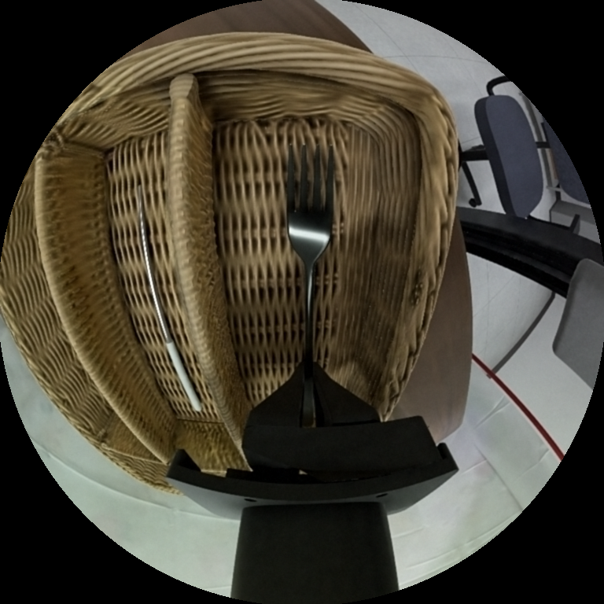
The camera's distance to the spot at pixel x=152, y=370 comes out to 15 cm.
Of the dark metal fork at x=311, y=233 and the white-handled chopstick at x=173, y=348, the one nearer the lens is the dark metal fork.
A straight line from the white-handled chopstick at x=173, y=348 to the dark metal fork at x=311, y=233 would be 12 cm long.
In this photo, of the spot at pixel x=78, y=360 and the spot at pixel x=529, y=237, the more distant one is the spot at pixel x=529, y=237.
The camera sees the spot at pixel x=71, y=259 at a depth of 6 cm.
The spot at pixel x=318, y=223 sits 11 cm from the camera.
From the camera's viewpoint, the farther of the spot at pixel x=403, y=123 and the spot at pixel x=447, y=288 is the spot at pixel x=447, y=288.
